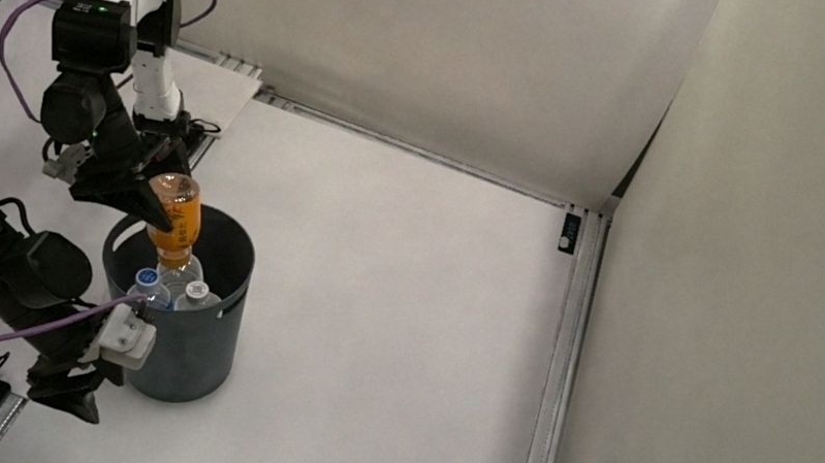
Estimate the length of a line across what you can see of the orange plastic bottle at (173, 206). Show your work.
Real span: about 11.6 cm
Opposite edges: (173, 173), (173, 261)
Span in pixels = 261 - 173 = 88 px
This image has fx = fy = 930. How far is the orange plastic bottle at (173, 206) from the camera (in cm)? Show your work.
Distance from the camera = focal length * real span / span in pixels = 930 * 11.6 / 88 = 122.6 cm
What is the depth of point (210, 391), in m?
1.374
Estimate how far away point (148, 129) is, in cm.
153.3
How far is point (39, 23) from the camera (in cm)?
180.8
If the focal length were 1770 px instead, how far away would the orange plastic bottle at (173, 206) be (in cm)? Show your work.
Distance from the camera = focal length * real span / span in pixels = 1770 * 11.6 / 88 = 233.3 cm
